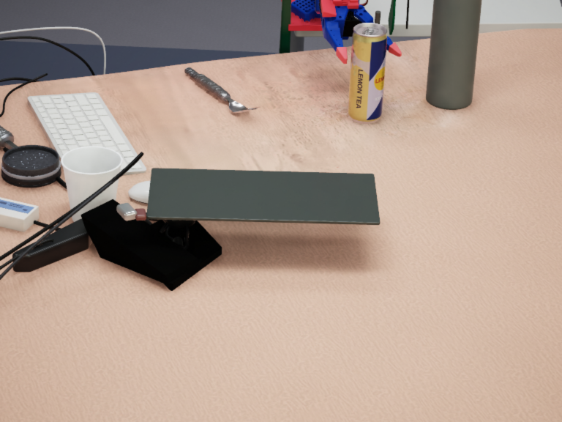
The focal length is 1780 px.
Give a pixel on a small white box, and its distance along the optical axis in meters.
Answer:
(10,217), 2.376 meters

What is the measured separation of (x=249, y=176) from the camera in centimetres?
238.8

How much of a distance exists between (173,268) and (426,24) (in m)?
0.949

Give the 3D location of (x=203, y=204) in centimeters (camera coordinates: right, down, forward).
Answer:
(-10.0, -0.9, 231.4)

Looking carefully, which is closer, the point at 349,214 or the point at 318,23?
the point at 349,214

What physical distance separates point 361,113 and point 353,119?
1.9 cm

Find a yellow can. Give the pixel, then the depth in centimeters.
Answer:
(373,71), 266.6 centimeters

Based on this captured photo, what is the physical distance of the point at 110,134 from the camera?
263.6 centimetres

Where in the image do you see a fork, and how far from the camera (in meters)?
(203, 80), 2.800 meters

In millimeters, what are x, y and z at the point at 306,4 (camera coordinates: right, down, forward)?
(44, -352, 3034)

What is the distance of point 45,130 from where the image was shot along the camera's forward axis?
2.631 metres

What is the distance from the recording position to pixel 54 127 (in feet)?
8.663

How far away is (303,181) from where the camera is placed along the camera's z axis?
238.1 cm

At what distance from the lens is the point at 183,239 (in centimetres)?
235.5

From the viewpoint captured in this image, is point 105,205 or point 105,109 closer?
point 105,205

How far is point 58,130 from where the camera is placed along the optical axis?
2632 mm

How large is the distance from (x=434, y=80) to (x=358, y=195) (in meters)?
0.463

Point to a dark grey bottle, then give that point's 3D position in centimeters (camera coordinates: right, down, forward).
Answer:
(445, 79), at (25.3, -20.2, 274.3)

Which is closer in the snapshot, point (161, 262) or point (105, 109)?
point (161, 262)

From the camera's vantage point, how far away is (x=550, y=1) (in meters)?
3.153

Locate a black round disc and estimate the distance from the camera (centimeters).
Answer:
(14, 171), 248.3 centimeters

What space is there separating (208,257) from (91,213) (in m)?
0.165
